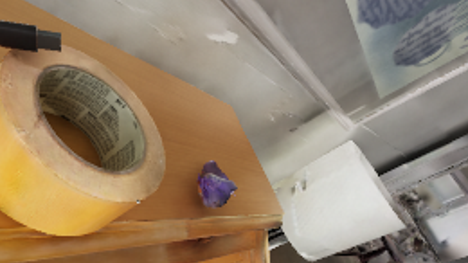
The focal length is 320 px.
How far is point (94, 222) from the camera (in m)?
0.194
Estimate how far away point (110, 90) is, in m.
0.233
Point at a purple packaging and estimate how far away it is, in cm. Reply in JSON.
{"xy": [218, 191], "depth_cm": 32.2}
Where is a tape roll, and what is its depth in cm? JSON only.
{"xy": [53, 204], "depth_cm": 17.0}
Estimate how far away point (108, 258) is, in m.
0.274
